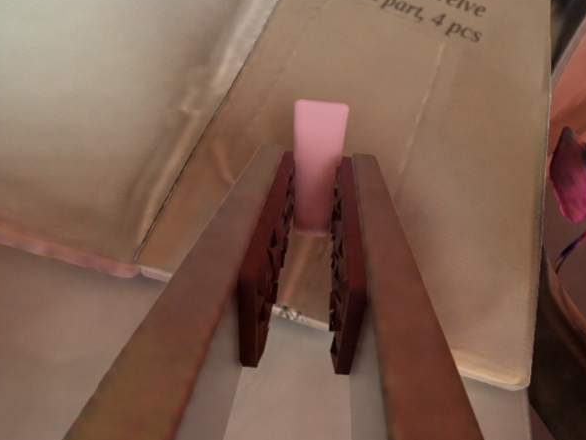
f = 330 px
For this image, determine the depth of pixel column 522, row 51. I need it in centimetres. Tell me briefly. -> 14.5 cm.
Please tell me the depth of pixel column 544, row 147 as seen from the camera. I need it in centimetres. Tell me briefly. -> 13.1 cm from the camera.
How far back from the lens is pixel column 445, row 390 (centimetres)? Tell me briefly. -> I'd estimate 2.6 cm.
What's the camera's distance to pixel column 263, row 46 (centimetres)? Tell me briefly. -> It's roughly 15.2 cm from the lens.
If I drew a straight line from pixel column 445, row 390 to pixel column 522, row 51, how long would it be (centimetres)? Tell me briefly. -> Straight line: 18.4 cm.
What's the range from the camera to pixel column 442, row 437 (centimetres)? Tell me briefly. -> Pixel column 442, row 437 sits about 2.3 cm away.
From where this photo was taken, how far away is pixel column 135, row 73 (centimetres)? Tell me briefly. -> Its depth is about 13.2 cm.
